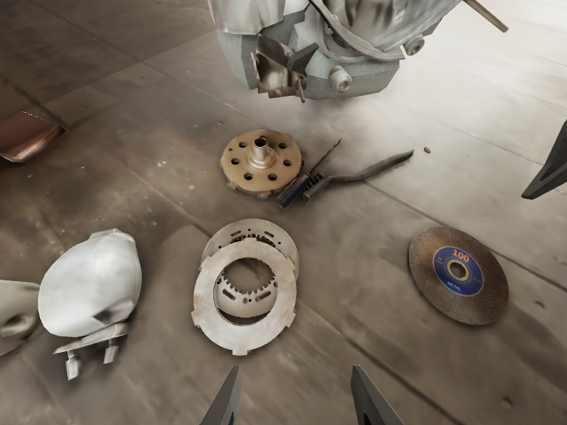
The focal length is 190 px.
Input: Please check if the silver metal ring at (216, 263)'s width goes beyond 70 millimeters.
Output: Yes.
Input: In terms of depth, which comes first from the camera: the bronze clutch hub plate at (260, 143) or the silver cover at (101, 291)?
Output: The silver cover.
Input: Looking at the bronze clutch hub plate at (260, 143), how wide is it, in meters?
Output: Roughly 0.103 meters.
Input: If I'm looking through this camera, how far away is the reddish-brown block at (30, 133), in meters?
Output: Roughly 0.253 meters.
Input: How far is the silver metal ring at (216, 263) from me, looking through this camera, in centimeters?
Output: Roughly 19.1 centimeters.
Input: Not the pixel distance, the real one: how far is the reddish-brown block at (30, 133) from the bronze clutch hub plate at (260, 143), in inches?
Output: Roughly 12.1 inches.
